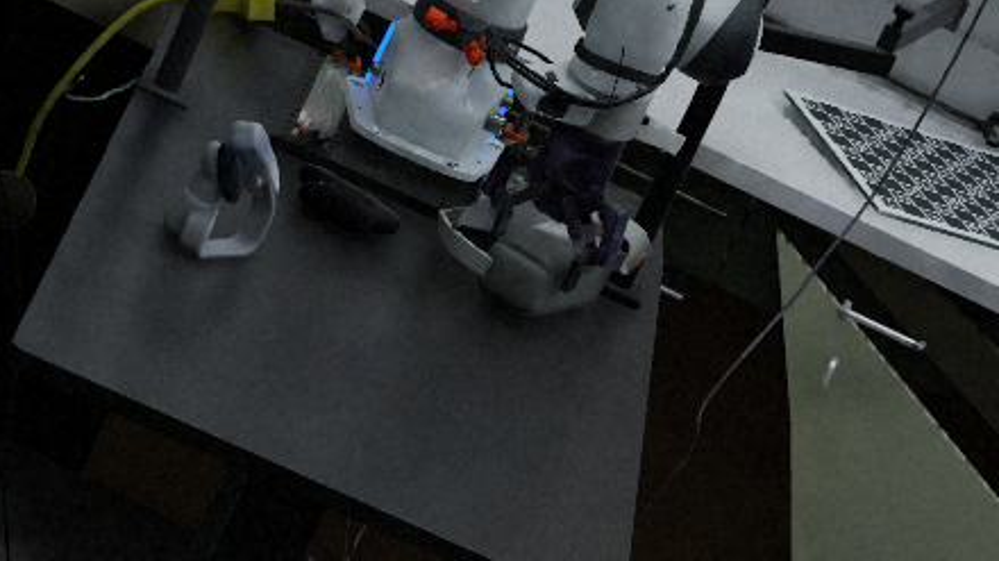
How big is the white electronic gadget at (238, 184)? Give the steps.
Real size ≈ 12.9 cm
Edge pixels: (194, 256), (267, 138)
Apparent size = √((267 − 194)² + (256 − 138)²) = 139 px
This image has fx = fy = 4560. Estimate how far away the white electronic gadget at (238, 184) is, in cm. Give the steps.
Depth = focal length × real size / apparent size = 4560 × 12.9 / 139 = 423.2 cm
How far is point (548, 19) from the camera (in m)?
5.308
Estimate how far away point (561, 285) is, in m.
4.465
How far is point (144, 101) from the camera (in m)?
4.611
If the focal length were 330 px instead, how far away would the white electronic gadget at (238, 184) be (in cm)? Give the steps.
Depth = focal length × real size / apparent size = 330 × 12.9 / 139 = 30.6 cm
